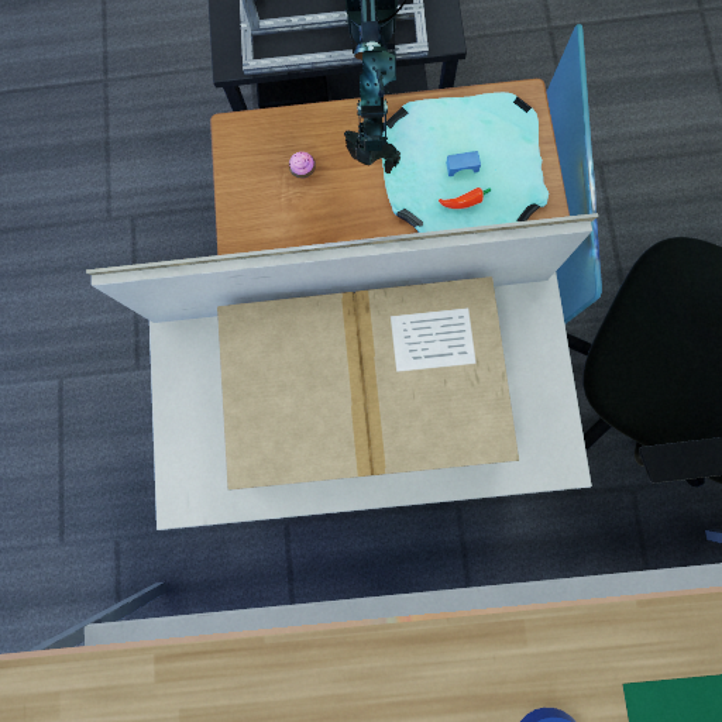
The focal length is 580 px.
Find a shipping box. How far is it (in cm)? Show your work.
Pixel: (346, 419)
Edge pixels: (223, 397), (506, 368)
Apparent size = sqrt((506 - 223)**2 + (397 - 368)**2) = 284 px
True size ~ 49.8 cm
Distance from the camera = focal length * true size / apparent size = 580 * 49.8 / 284 = 101.7 cm
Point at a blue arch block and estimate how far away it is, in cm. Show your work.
Pixel: (468, 162)
Edge pixels: (447, 165), (480, 161)
Apparent size = sqrt((480 - 447)**2 + (165 - 161)**2) = 33 px
True size ~ 6.3 cm
Distance from the camera = focal length * true size / apparent size = 580 * 6.3 / 33 = 110.7 cm
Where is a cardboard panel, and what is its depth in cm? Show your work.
Pixel: (199, 260)
Edge pixels: (86, 272), (597, 216)
Apparent size = sqrt((597 - 86)**2 + (272 - 216)**2) = 514 px
True size ~ 81.5 cm
Distance from the camera = focal length * true size / apparent size = 580 * 81.5 / 514 = 92.0 cm
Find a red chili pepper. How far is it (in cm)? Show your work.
Pixel: (470, 198)
Edge pixels: (444, 206), (489, 192)
Apparent size = sqrt((489 - 444)**2 + (206 - 192)**2) = 47 px
True size ~ 8.6 cm
Distance from the camera = focal length * true size / apparent size = 580 * 8.6 / 47 = 106.1 cm
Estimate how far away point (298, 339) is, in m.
1.029
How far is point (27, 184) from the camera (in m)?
1.897
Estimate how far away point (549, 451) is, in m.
1.111
